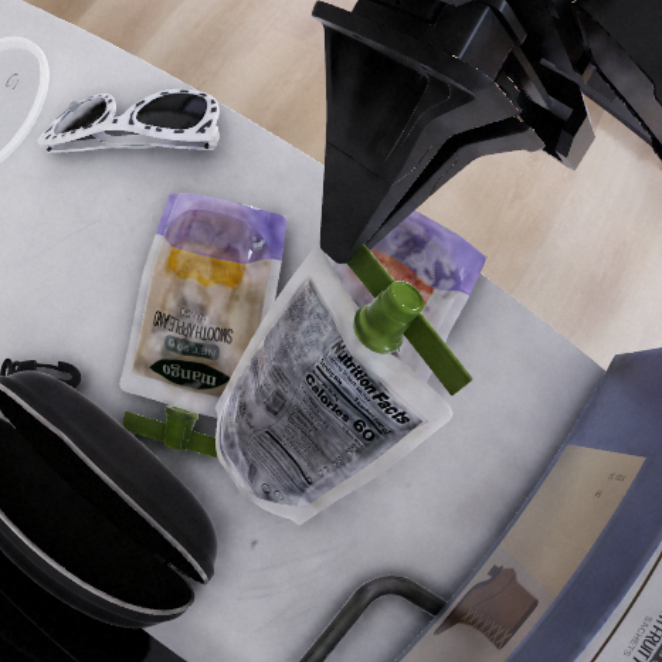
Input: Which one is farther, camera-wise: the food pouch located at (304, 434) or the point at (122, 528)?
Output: the point at (122, 528)
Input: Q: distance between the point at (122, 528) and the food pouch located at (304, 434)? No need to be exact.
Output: 14 cm
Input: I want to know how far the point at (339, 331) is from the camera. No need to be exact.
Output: 18 cm
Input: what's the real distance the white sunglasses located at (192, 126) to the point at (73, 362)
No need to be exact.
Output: 15 cm
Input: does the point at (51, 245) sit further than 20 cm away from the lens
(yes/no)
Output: yes
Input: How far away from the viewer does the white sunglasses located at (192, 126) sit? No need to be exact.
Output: 25 cm
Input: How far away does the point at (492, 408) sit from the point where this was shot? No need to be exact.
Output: 26 cm
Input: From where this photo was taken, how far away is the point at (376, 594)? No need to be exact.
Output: 24 cm
